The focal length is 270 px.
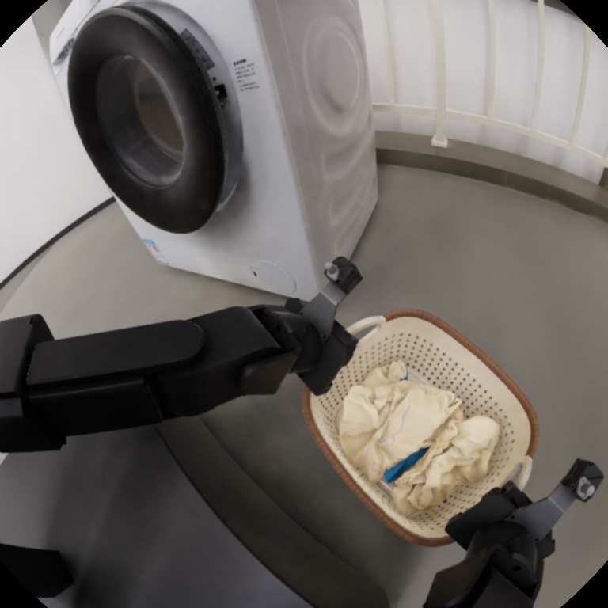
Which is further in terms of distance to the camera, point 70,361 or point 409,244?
point 409,244

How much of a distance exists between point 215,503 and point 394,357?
0.36 metres

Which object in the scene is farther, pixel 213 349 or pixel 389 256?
pixel 389 256

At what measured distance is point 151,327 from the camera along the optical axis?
18.8cm

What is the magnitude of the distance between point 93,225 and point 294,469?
1.86m

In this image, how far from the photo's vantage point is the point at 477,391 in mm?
335

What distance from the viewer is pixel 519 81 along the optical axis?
0.66 metres

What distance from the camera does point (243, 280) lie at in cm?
65.7

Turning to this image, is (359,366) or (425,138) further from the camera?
(425,138)

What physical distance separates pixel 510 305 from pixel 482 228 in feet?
0.99

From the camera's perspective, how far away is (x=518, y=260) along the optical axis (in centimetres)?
60.7

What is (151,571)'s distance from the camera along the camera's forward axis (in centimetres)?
14.7

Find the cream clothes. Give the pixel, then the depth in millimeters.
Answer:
(377, 431), 343 millimeters

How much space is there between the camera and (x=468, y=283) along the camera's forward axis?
596 millimetres

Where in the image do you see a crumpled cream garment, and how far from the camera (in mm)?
[453, 469], 308 mm

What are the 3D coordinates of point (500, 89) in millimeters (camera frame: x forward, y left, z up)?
(751, -909, 990)

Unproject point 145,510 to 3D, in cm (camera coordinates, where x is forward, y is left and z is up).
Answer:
(19.1, 16.3, -21.2)

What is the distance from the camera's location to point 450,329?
0.34m

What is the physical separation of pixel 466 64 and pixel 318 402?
147.2 cm
